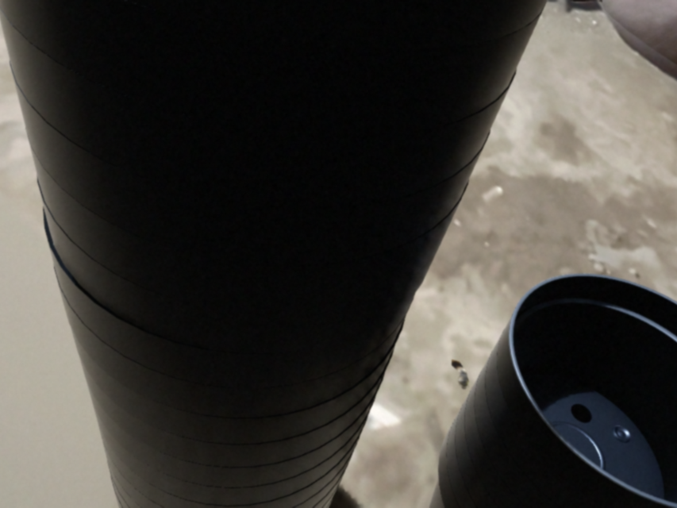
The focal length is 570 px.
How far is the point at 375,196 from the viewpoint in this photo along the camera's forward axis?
135 millimetres

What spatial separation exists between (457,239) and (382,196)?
53.3 centimetres

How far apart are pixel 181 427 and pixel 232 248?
0.096m

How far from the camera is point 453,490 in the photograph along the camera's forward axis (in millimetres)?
356

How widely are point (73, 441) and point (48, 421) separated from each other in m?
0.027

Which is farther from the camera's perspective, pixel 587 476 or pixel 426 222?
pixel 587 476

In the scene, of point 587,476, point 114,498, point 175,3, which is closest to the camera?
point 175,3

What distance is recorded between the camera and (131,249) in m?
0.146

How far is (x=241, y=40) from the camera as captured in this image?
101 millimetres

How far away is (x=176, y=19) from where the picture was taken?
10.0 cm

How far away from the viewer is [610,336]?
367 millimetres

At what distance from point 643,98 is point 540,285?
0.777 metres

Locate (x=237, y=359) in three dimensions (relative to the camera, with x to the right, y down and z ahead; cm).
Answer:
(-3.0, 3.2, 17.1)

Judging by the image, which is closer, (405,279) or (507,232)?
(405,279)

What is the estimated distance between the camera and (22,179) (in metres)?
0.592

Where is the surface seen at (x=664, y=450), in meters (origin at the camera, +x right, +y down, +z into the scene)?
(0.203, 0.122, 0.355)

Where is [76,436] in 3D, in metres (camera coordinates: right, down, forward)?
(-0.200, 0.140, 0.442)

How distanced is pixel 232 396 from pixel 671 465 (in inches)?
11.75

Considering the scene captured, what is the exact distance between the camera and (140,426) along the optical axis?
215 mm

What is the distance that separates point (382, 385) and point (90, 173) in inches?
16.49

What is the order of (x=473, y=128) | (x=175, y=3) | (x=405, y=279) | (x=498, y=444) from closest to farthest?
(x=175, y=3), (x=473, y=128), (x=405, y=279), (x=498, y=444)

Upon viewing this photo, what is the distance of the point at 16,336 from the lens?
1.588 feet
